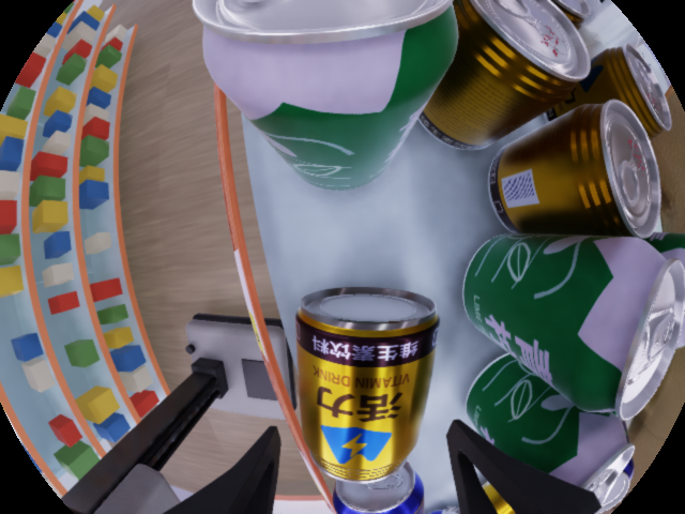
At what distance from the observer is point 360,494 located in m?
0.118

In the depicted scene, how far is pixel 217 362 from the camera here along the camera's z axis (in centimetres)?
93.7

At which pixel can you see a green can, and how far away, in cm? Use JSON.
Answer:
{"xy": [572, 296], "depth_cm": 5.6}

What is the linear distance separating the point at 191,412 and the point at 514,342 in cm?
98.9

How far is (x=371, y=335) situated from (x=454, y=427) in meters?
0.065

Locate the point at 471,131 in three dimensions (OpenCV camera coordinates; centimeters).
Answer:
(6.5, -6.3, 10.7)

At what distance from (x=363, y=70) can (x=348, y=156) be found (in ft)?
0.125

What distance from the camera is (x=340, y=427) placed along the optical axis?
0.088m

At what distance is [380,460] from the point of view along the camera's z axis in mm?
88

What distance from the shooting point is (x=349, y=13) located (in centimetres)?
3.0

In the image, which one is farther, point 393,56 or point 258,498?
point 258,498

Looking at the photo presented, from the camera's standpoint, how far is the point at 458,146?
12.9 cm

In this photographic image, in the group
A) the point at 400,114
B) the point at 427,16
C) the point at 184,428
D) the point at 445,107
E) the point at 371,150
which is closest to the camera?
the point at 427,16

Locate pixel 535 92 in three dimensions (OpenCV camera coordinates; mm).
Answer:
(70, -60, 61)

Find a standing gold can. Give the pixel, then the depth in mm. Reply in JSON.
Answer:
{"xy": [595, 157], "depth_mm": 55}

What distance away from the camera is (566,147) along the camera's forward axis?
67 mm

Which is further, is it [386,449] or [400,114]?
[386,449]

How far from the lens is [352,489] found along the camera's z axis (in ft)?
0.402
